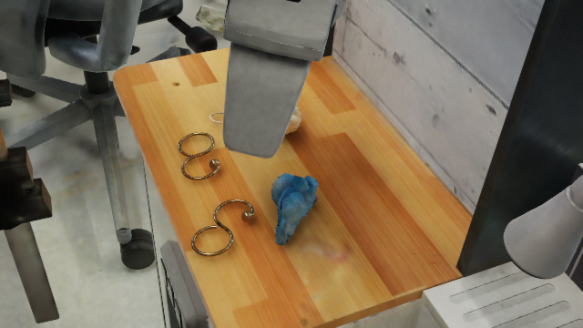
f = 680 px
Report the depth value at the spot at pixel (422, 311). Reply in plain English.
It's 55.6 cm away.
Work out how far the blue plush toy at pixel (289, 198) is from the camera's viewpoint. Reply in plain English.
I'd estimate 55.9 cm.
For this image, determine the depth of the tap spout at pixel (548, 244). Reply in plain English.
Estimated at 37.7 cm.
Quick one: depth of the metal hook at pixel (245, 215)? Reply in plain English.
Somewhere near 58.2 cm.
Are the camera and the spot at pixel (89, 160) separated by more than 100 cm?
Yes
From where this photo was taken, how far away is the spot at pixel (509, 240)? Reply in plain English.
Its depth is about 39.5 cm.
